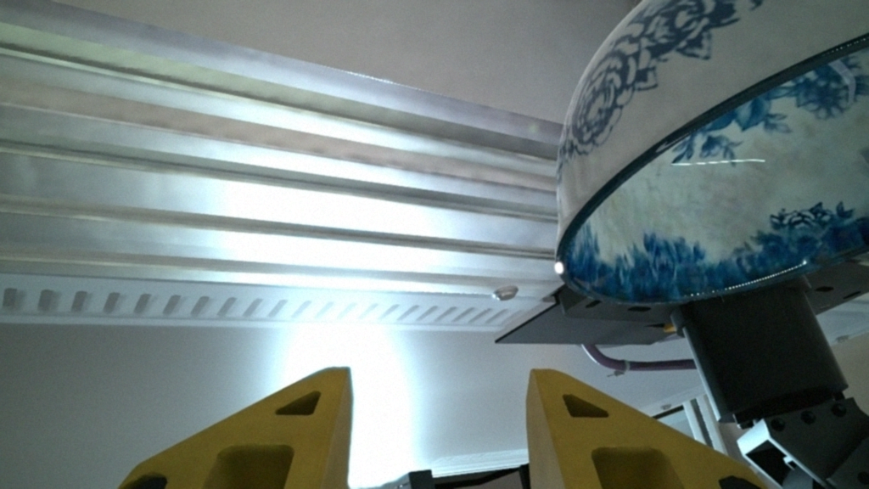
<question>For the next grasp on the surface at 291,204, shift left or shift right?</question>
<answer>left</answer>
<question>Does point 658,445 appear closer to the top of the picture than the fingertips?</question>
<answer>no</answer>
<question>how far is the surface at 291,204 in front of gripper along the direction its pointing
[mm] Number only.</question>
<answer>98</answer>
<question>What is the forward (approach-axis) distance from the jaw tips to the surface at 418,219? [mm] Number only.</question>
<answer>114</answer>
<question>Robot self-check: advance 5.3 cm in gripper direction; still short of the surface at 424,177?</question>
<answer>yes</answer>
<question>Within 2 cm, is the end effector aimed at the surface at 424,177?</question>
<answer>no</answer>
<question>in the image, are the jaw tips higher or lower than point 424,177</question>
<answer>lower</answer>
